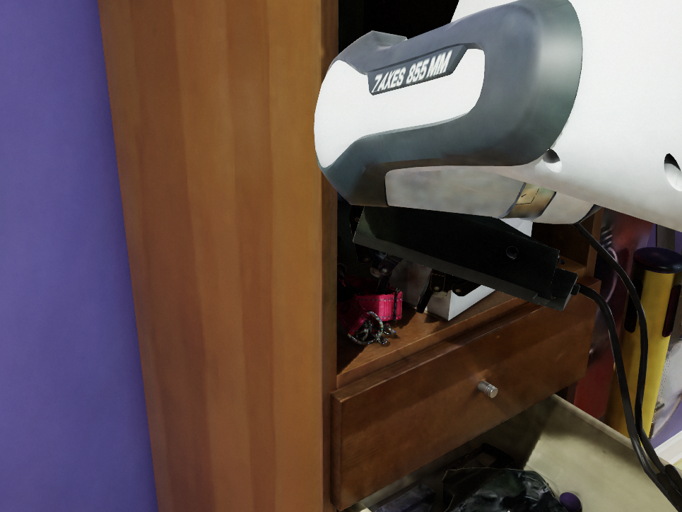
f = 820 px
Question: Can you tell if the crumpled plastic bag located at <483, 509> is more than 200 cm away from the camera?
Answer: no

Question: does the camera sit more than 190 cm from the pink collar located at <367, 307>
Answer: no

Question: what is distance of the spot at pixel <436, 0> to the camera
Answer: 95.0 cm

